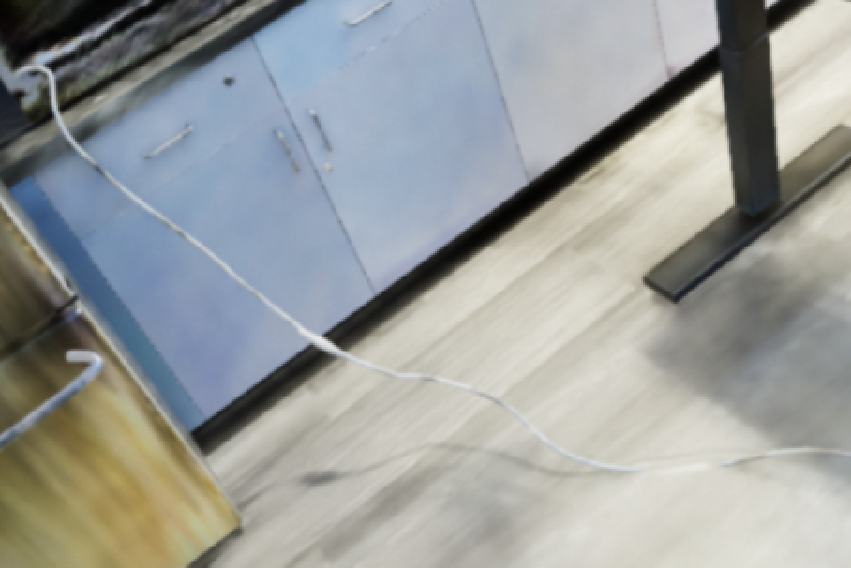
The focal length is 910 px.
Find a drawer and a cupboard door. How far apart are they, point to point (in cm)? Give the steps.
Drawer: pixel (194, 134), depth ≈ 177.7 cm
Cupboard door: pixel (387, 132), depth ≈ 200.3 cm
Offset across the image ≈ 39.2 cm
Depth offset = 200.3 - 177.7 = 22.6 cm
Total distance = sqrt(offset across the image^2 + depth offset^2) = sqrt(39.2^2 + 22.6^2) = 45.2 cm
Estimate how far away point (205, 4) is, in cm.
175.2
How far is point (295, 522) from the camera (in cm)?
188.5
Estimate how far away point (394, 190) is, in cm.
207.7
